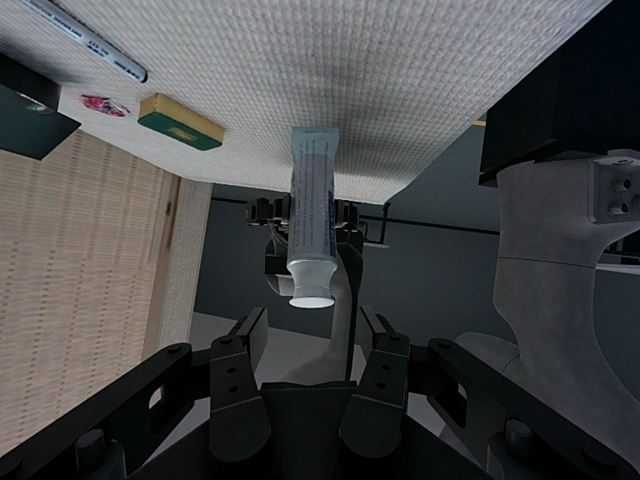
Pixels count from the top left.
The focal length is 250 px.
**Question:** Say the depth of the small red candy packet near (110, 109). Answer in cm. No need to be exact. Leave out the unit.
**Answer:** 38

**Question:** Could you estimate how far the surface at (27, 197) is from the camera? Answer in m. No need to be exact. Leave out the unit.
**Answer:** 0.62

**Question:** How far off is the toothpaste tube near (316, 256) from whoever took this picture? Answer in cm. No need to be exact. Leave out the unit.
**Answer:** 16

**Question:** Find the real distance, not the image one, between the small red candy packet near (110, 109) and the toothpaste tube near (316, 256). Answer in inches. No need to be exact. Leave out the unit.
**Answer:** 17

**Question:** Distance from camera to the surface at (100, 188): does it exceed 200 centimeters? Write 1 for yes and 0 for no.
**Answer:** 0

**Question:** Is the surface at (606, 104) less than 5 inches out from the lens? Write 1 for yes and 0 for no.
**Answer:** 0

